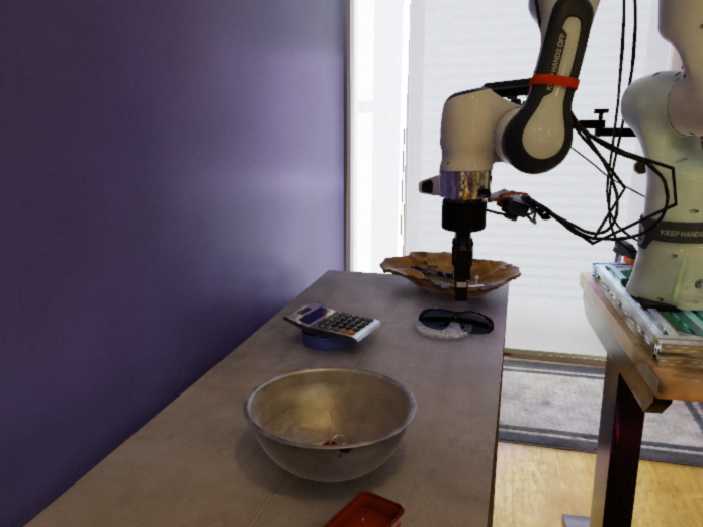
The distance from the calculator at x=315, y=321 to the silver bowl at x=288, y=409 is 31.4 centimetres.
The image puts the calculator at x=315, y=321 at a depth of 107.3 centimetres.
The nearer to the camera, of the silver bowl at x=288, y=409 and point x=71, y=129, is point x=71, y=129.
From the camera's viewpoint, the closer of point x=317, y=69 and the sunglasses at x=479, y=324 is the sunglasses at x=479, y=324.
